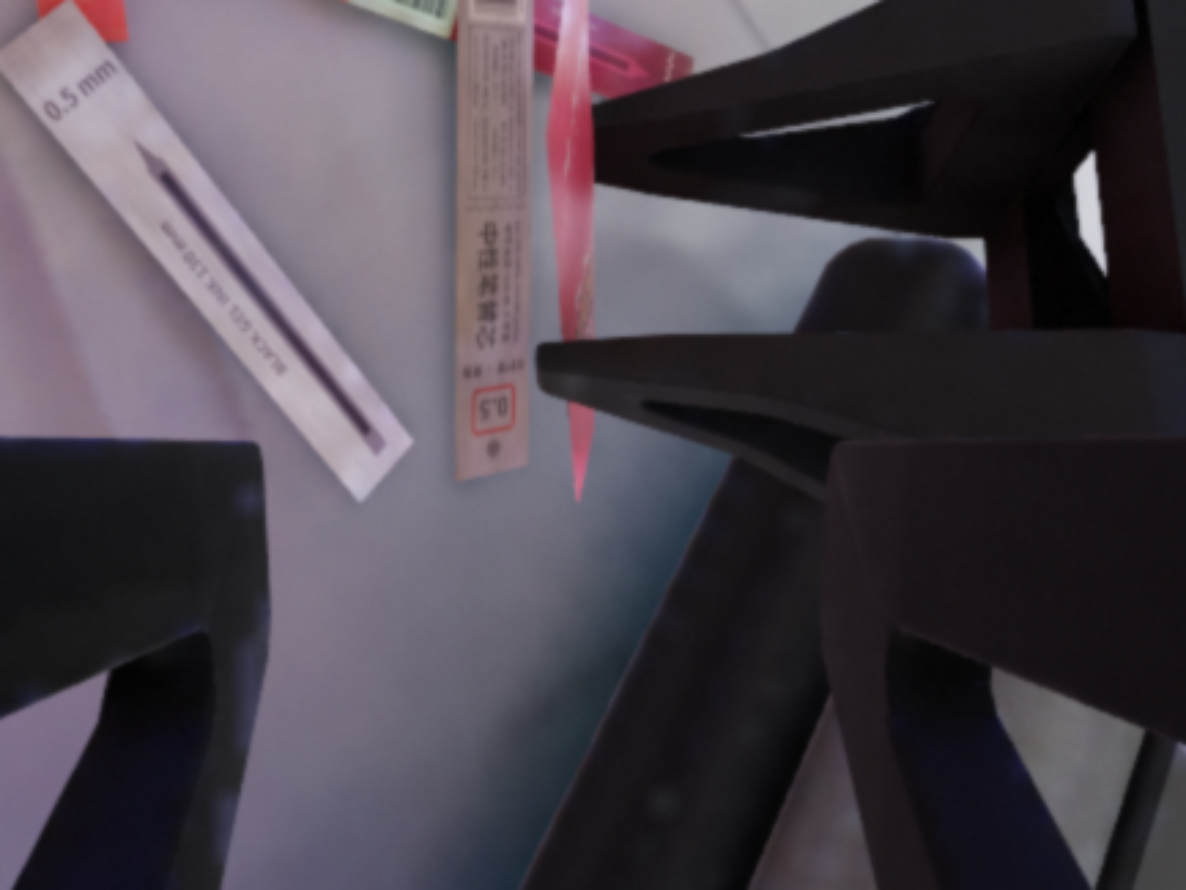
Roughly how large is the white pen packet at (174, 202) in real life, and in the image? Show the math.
Real span ≈ 17.2 cm
Opposite edges: (29, 27), (393, 465)
Span in pixels = √((393 - 29)² + (465 - 27)²) = 570 px
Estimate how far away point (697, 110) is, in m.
0.18
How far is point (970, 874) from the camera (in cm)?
6.1
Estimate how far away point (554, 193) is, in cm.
12.8
